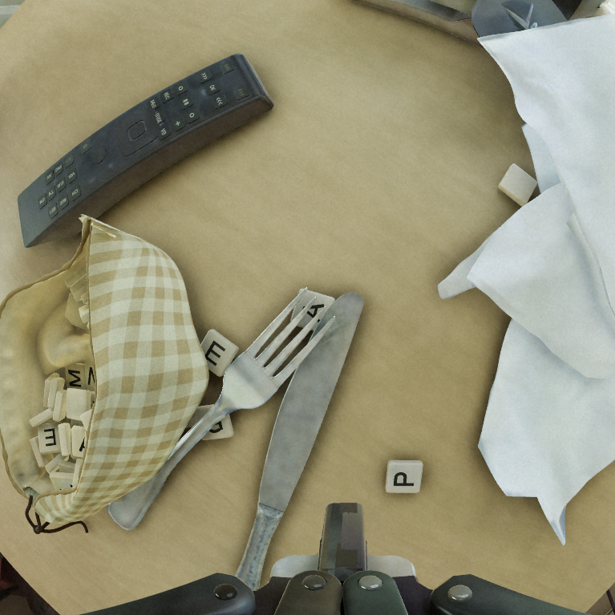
- Please give the horizontal and the vertical move that line up the jaws with the crumpled white sheet seen at (x=588, y=351).
A. left by 12.0 cm; up by 5.3 cm B. right by 12.0 cm; down by 5.3 cm C. right by 12.0 cm; up by 5.3 cm D. left by 12.0 cm; down by 5.3 cm
- C. right by 12.0 cm; up by 5.3 cm
- Relative to the hand, does the tile seen at (x=408, y=482) fall on the left or right?
A. right B. left
- A. right
- Tool tip moves 2 cm along its heading. Still short of the checkered bag seen at (x=153, y=416) afterwards?
A. No B. Yes
- B. Yes
- how far sideways is the silver knife from the tool tip
A. left by 3.0 cm B. right by 3.0 cm
- A. left by 3.0 cm
- Would the gripper still be short of the tile seen at (x=408, y=482) after advancing 5 cm in the direction it points?
A. Yes B. No
- A. Yes
- Is pixel (x=307, y=40) less than 50 cm away from the gripper tips or not?
A. No B. Yes
- B. Yes
